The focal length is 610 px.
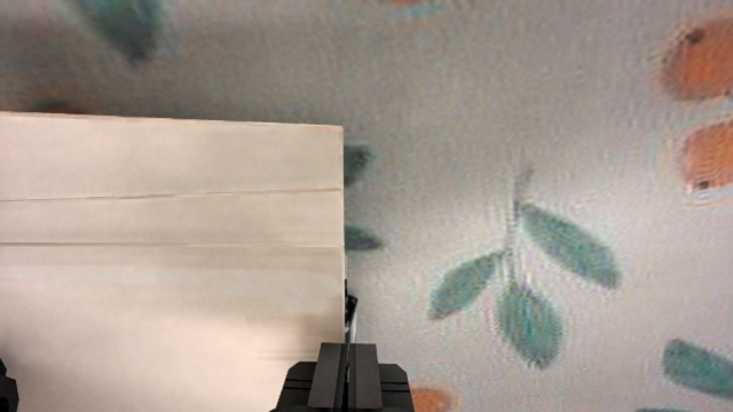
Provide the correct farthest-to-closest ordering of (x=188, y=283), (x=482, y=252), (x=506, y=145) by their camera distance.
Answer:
(x=482, y=252) → (x=506, y=145) → (x=188, y=283)

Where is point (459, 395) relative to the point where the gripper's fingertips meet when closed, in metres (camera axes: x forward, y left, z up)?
(0.085, -0.040, -0.027)

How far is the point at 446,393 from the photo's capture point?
0.23m

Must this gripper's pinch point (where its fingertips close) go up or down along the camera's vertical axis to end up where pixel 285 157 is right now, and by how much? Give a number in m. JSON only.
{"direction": "up", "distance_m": 0.054}

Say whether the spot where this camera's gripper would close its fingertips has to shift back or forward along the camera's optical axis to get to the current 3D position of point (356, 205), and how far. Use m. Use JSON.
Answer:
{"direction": "forward", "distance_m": 0.027}

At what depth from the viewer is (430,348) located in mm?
215

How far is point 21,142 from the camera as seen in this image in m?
0.12

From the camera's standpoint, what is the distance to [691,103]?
15.4 centimetres

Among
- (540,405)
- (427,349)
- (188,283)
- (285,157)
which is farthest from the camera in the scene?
(540,405)

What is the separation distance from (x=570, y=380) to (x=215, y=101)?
0.16 metres

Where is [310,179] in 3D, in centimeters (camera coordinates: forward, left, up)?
(12.3, 1.1, 0.5)

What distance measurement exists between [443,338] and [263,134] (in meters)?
0.12

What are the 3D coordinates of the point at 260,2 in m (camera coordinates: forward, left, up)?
(0.139, 0.024, 0.046)

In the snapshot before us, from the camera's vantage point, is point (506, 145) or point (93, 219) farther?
point (506, 145)

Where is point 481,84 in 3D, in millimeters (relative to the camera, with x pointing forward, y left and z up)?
(151, -28, 30)

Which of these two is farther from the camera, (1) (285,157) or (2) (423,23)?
(2) (423,23)

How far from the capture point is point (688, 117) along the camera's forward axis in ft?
0.51

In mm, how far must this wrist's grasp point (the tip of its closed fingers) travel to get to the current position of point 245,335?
28

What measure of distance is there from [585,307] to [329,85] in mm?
114

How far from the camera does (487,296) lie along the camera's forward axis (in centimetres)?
19.8

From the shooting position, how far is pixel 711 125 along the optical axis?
158mm

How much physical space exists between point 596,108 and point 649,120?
1.5cm

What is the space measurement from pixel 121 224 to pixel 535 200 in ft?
0.36

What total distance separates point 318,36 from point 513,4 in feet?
0.15

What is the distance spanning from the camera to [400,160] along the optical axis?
165 mm

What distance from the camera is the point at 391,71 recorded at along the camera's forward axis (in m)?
0.15

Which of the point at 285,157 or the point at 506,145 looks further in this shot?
the point at 506,145
